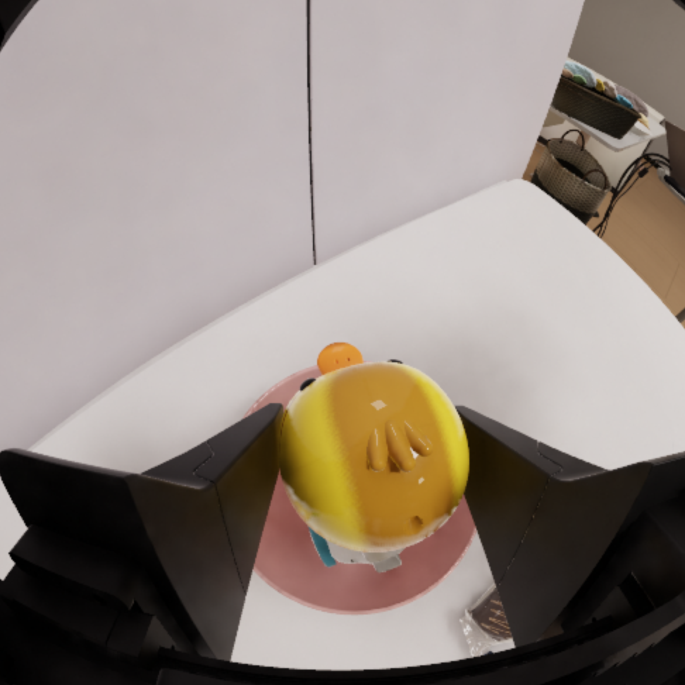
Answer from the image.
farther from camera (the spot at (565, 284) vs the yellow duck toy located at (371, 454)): the spot at (565, 284)
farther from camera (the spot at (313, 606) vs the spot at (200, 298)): the spot at (200, 298)
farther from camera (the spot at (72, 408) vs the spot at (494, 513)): the spot at (72, 408)
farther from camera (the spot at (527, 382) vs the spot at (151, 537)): the spot at (527, 382)
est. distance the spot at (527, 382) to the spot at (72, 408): 16.8 inches
